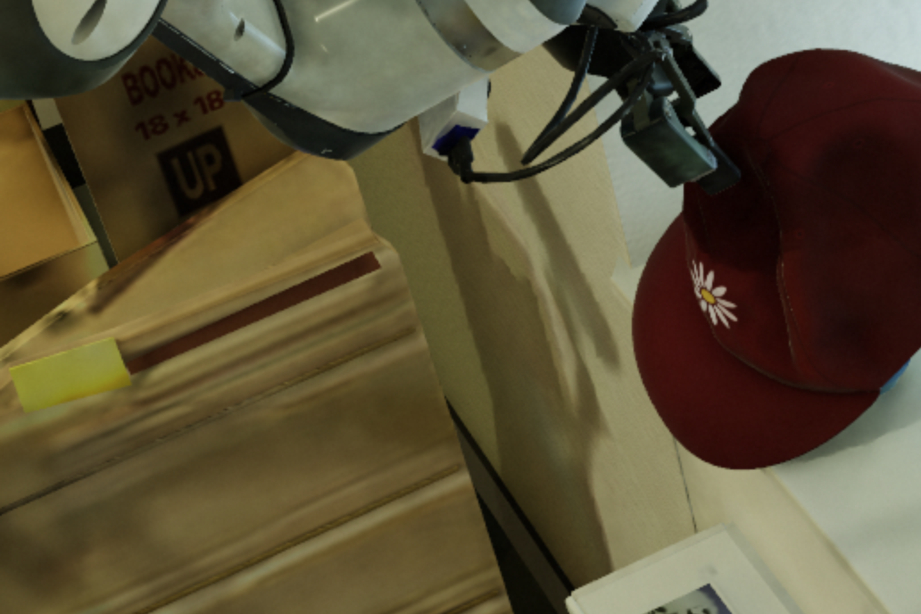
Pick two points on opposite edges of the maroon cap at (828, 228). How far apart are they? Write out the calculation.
Physical span ~ 27.2 cm
Endpoints: (719, 467), (903, 66)
Apparent span = sqrt((903 - 719)**2 + (467 - 66)**2) = 441 px
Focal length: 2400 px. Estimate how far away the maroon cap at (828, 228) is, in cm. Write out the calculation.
Distance from the camera = focal length * physical span / apparent span = 2400 * 27.2 / 441 = 148.0 cm
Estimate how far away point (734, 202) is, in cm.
141.6
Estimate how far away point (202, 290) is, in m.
1.885
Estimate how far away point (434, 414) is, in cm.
191.0
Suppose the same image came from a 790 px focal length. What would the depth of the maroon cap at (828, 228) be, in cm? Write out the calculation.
Distance from the camera = focal length * physical span / apparent span = 790 * 27.2 / 441 = 48.7 cm
